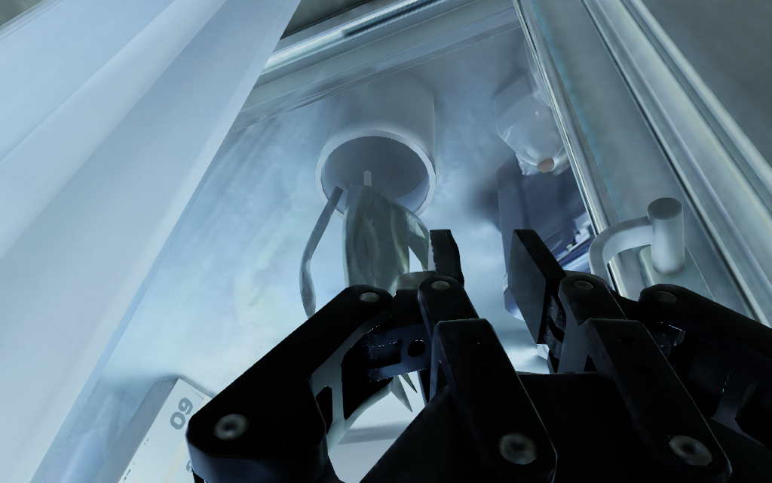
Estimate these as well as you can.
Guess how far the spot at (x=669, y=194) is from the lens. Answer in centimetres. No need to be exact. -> around 41 cm
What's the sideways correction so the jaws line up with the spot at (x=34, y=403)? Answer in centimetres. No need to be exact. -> 25 cm left
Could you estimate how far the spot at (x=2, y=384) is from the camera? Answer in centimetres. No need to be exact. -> around 31 cm
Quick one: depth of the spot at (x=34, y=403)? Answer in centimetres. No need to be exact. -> around 31 cm
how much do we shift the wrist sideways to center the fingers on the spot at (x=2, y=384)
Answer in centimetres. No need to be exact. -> 27 cm left
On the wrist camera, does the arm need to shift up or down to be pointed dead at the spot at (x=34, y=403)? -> down
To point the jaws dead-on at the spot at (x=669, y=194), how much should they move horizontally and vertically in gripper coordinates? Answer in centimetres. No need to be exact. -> 20 cm right / 6 cm down
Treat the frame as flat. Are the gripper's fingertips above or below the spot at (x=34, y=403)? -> above
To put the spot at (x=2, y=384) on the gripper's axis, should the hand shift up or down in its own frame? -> down
